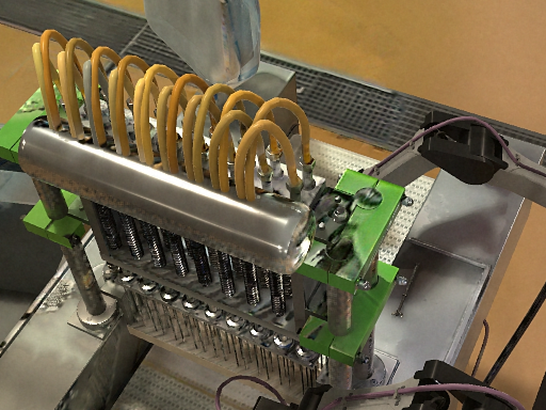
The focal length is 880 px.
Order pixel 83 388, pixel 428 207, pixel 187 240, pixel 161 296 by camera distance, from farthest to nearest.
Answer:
1. pixel 428 207
2. pixel 83 388
3. pixel 161 296
4. pixel 187 240

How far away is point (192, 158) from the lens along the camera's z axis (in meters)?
1.045

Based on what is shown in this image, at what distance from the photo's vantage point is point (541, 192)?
59.58 inches

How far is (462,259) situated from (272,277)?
53.5 cm

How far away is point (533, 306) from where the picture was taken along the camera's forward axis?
1.331m

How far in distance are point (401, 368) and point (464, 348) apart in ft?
0.490

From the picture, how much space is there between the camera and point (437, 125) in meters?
1.477

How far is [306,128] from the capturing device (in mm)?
1080

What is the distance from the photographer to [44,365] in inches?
63.77

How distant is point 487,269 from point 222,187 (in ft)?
2.605

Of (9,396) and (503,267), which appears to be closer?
(9,396)

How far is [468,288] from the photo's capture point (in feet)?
5.440

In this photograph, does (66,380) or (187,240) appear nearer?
(187,240)

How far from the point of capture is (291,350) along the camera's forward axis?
1.468 m

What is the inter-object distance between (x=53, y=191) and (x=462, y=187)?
0.849m

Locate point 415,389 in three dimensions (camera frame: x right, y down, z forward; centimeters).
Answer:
(16.7, 21.6, 104.3)

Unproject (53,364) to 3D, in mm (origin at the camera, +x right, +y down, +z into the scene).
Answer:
(-401, 292, 1620)

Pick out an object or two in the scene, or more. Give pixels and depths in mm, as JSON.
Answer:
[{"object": "hose", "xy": [180, 84], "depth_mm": 1031}]
